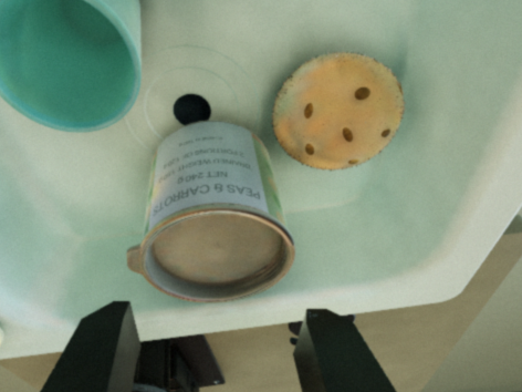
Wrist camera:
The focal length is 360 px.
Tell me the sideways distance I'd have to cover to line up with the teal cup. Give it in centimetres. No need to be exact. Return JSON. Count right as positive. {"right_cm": -6}
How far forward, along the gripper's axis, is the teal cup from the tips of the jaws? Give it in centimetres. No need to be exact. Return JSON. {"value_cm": 5}
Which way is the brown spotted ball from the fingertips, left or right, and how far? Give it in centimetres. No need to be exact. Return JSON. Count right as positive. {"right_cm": 5}
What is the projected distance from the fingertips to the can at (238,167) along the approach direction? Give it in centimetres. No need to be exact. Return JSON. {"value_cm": 6}
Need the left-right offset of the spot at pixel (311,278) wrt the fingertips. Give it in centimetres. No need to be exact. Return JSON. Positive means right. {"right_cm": 5}
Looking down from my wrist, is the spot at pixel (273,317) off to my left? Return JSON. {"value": false}
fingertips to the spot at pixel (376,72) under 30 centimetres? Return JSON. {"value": true}
